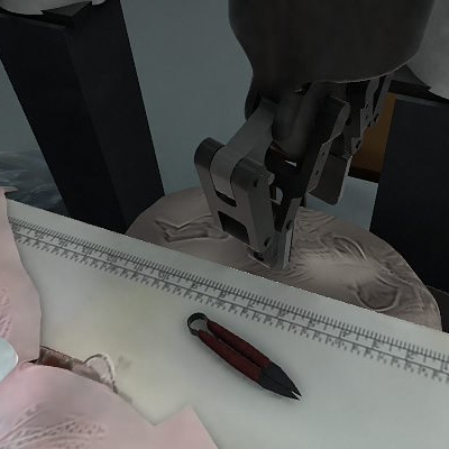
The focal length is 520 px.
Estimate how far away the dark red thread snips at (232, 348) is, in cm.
40.1
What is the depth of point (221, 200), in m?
0.205
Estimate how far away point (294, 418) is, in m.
0.361
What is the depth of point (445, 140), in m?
0.622
